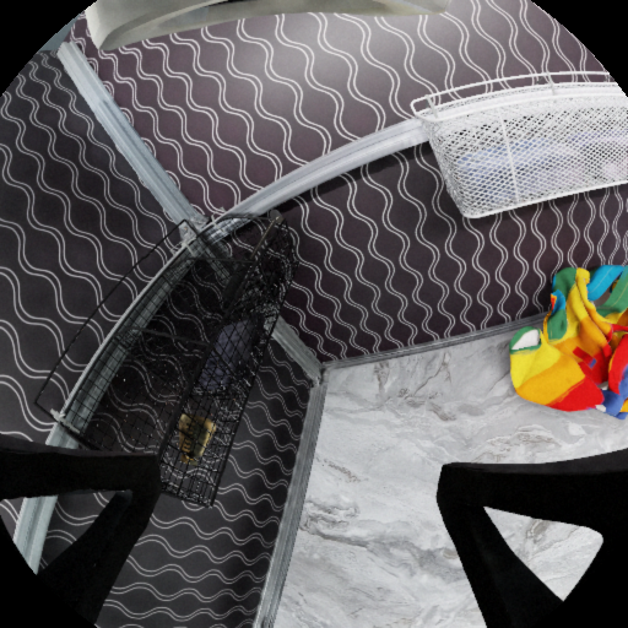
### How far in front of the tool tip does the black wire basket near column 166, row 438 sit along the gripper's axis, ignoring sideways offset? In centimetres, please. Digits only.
7.3

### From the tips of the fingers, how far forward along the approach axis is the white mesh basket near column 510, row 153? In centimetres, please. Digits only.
7.5

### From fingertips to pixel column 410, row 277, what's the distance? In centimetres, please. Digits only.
42.8

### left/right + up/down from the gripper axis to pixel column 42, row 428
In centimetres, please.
left by 27.8 and down by 5.9

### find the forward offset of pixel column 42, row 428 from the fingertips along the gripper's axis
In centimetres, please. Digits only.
8.7

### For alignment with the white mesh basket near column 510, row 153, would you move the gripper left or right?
right

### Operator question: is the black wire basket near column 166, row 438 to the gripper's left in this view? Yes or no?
yes

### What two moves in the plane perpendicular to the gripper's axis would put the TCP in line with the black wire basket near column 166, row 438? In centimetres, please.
left by 8.9 and down by 2.0

